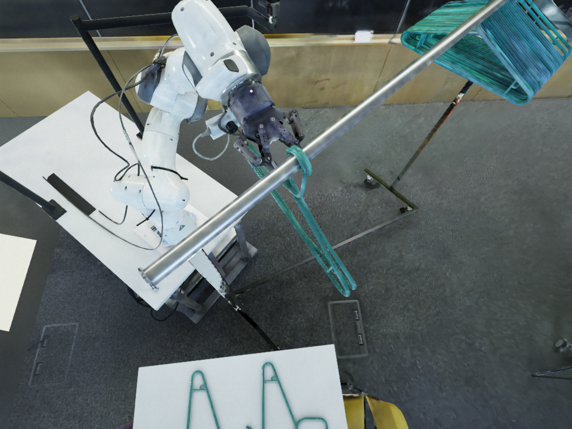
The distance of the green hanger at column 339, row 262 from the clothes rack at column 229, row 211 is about 0.251 meters.
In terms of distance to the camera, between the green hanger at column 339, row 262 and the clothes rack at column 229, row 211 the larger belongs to the green hanger.
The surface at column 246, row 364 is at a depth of 1.077 meters.
